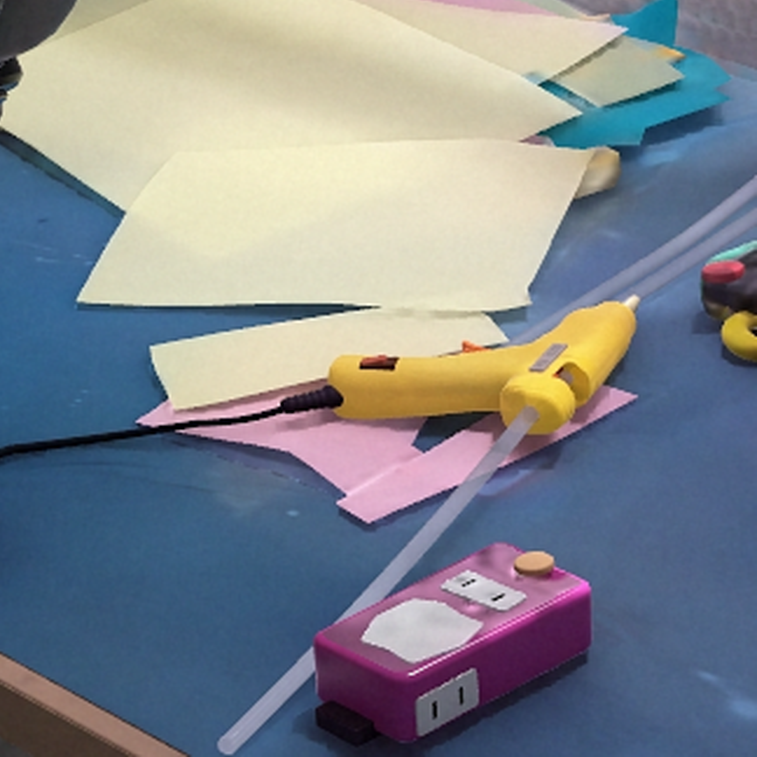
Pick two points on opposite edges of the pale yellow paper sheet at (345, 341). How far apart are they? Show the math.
Actual span ≈ 15.0 cm
Edges: (159, 379), (485, 314)
Apparent span = sqrt((485 - 159)^2 + (379 - 314)^2) = 332 px
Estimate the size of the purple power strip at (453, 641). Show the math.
Actual span ≈ 11.3 cm
Edges: (315, 711), (579, 579)
Apparent span = sqrt((579 - 315)^2 + (711 - 579)^2) = 295 px
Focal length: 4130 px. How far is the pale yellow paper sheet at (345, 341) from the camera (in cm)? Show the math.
Distance from the camera = focal length * actual span / apparent span = 4130 * 15.0 / 332 = 186.6 cm
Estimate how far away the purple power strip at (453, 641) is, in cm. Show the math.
Distance from the camera = focal length * actual span / apparent span = 4130 * 11.3 / 295 = 158.2 cm
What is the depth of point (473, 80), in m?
2.042
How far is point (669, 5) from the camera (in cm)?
206.3
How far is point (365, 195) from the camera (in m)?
1.943
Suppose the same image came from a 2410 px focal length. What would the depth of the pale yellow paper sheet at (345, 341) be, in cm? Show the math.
Distance from the camera = focal length * actual span / apparent span = 2410 * 15.0 / 332 = 108.9 cm
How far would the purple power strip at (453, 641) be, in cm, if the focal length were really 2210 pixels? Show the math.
Distance from the camera = focal length * actual span / apparent span = 2210 * 11.3 / 295 = 84.7 cm
